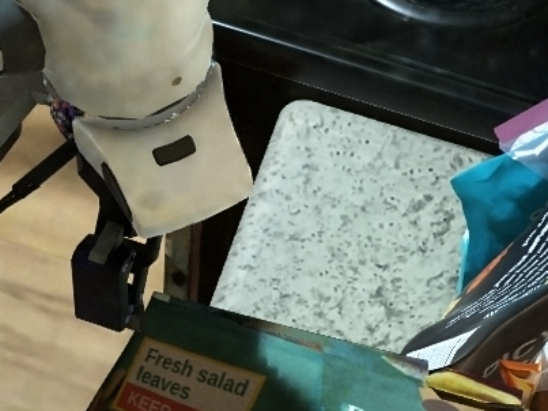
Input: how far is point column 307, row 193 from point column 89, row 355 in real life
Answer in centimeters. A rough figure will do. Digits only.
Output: 92
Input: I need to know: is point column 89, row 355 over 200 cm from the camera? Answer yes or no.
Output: Yes.
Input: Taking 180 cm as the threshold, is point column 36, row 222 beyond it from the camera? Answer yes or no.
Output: Yes.
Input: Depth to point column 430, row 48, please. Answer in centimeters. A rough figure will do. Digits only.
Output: 242
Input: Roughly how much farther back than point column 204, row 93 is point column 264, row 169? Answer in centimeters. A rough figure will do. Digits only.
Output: 61
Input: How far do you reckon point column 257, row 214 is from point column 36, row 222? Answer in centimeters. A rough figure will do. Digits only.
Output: 98
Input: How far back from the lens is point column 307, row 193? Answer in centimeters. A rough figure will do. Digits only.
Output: 242
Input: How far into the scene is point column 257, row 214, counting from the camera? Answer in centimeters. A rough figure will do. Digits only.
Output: 241
